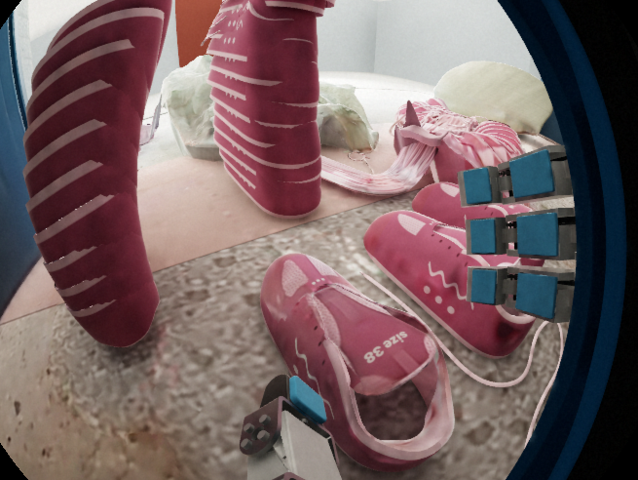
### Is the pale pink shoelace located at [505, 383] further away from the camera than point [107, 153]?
yes

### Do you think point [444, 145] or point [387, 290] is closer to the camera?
point [387, 290]

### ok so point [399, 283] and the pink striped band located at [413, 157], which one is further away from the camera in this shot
the pink striped band located at [413, 157]

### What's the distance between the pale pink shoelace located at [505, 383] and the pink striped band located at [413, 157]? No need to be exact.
0.46 meters

